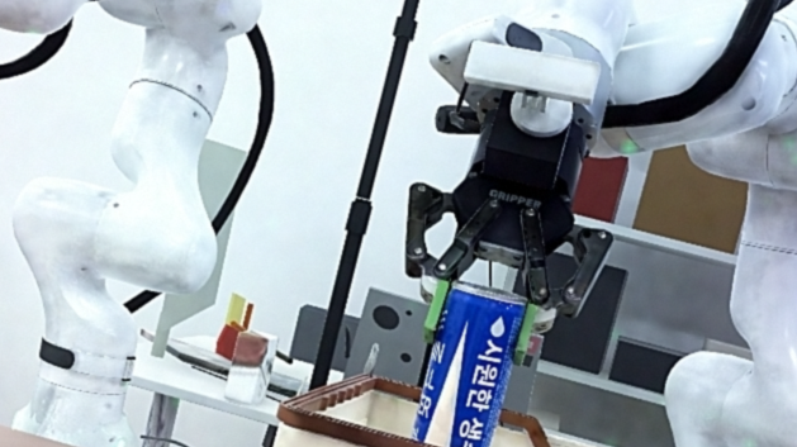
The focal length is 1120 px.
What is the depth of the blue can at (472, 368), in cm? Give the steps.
Actual size ≈ 5.2 cm
Edges: (430, 358), (509, 377)
Size in pixels = √((509 - 430)² + (377 - 358)²) = 81 px
Depth = focal length × actual size / size in pixels = 1120 × 5.2 / 81 = 71.9 cm
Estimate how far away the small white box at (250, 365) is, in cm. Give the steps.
Actual size ≈ 12.1 cm
Edges: (242, 402), (259, 331)
Size in pixels = √((259 - 242)² + (402 - 331)²) = 73 px
Depth = focal length × actual size / size in pixels = 1120 × 12.1 / 73 = 185.6 cm
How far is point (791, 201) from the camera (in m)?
1.229
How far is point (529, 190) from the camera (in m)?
0.750
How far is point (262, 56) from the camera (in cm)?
148.4
